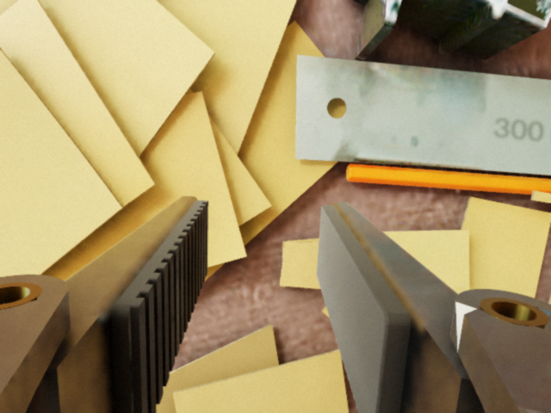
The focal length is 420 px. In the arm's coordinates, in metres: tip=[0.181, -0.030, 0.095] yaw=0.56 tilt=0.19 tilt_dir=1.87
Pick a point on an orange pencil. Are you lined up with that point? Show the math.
Orange pencil: pixel (540, 185)
Going straight down, the gripper lands at: (257, 224)
Gap right in the image ≈ 0.112 m
Gap up in the image ≈ 0.021 m
Image right, in the arm's axes = (cos(yaw), sin(yaw)) = (cos(0.56), sin(0.56)) = (0.847, 0.531)
Image up, in the arm's axes = (-sin(yaw), cos(yaw)) = (-0.531, 0.847)
Move = gap right · image right + gap up · image up = 0.112 · (0.847, 0.531) + 0.021 · (-0.531, 0.847) = (0.084, 0.077) m
Goal = tip + move = (0.181, -0.030) + (0.084, 0.077) = (0.265, 0.047) m
Length of the move = √(0.084² + 0.077²) = 0.114 m
Lined up (within 0.02 m)? 0.114 ≥ 0.02, so no
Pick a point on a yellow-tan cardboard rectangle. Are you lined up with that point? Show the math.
Yellow-tan cardboard rectangle: pixel (238, 362)
Going straight down, the gripper lands at: (257, 224)
Gap right in the image ≈ -0.005 m
Gap up in the image ≈ -0.053 m
Image right, in the arm's axes = (cos(yaw), sin(yaw)) = (cos(0.56), sin(0.56)) = (0.847, 0.531)
Image up, in the arm's axes = (-sin(yaw), cos(yaw)) = (-0.531, 0.847)
Move = gap right · image right + gap up · image up = -0.005 · (0.847, 0.531) + (-0.053) · (-0.531, 0.847) = (0.024, -0.048) m
Goal = tip + move = (0.181, -0.030) + (0.024, -0.048) = (0.205, -0.078) m
Length of the move = √(0.024² + (-0.048)²) = 0.054 m
Lined up (within 0.02 m)? 0.054 ≥ 0.02, so no
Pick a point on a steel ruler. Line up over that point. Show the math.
Steel ruler: pixel (521, 107)
Going straight down, the gripper lands at: (257, 224)
Gap right in the image ≈ 0.102 m
Gap up in the image ≈ 0.052 m
Image right, in the arm's axes = (cos(yaw), sin(yaw)) = (cos(0.56), sin(0.56)) = (0.847, 0.531)
Image up, in the arm's axes = (-sin(yaw), cos(yaw)) = (-0.531, 0.847)
Move = gap right · image right + gap up · image up = 0.102 · (0.847, 0.531) + 0.052 · (-0.531, 0.847) = (0.059, 0.098) m
Goal = tip + move = (0.181, -0.030) + (0.059, 0.098) = (0.240, 0.068) m
Length of the move = √(0.059² + 0.098²) = 0.114 m
Already lined up (within 0.02 m)? 0.114 ≥ 0.02, so no
